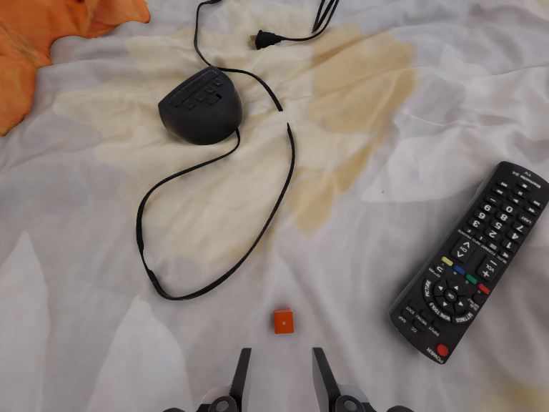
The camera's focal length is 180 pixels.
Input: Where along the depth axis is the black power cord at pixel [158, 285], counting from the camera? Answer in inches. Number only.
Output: 6.8
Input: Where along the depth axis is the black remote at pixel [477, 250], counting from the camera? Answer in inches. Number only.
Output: 6.4
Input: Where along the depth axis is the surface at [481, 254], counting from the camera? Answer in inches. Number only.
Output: 6.3
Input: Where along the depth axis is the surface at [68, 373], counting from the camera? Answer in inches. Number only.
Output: 6.0
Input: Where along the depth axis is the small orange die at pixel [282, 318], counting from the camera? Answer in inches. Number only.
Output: 6.2
